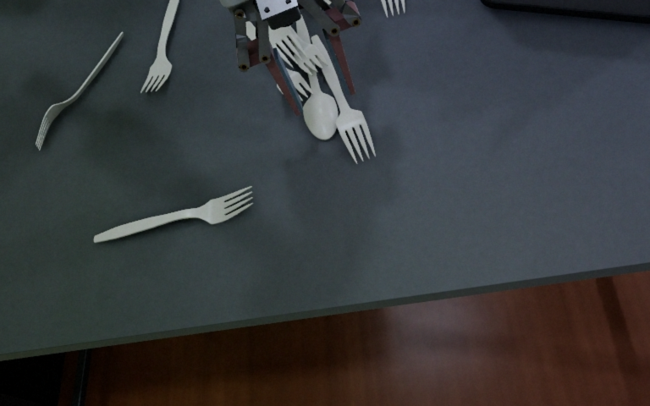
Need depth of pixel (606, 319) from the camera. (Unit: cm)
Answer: 113.8
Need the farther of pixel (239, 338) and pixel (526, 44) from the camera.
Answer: pixel (239, 338)
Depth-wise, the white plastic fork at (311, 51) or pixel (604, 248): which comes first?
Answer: pixel (604, 248)
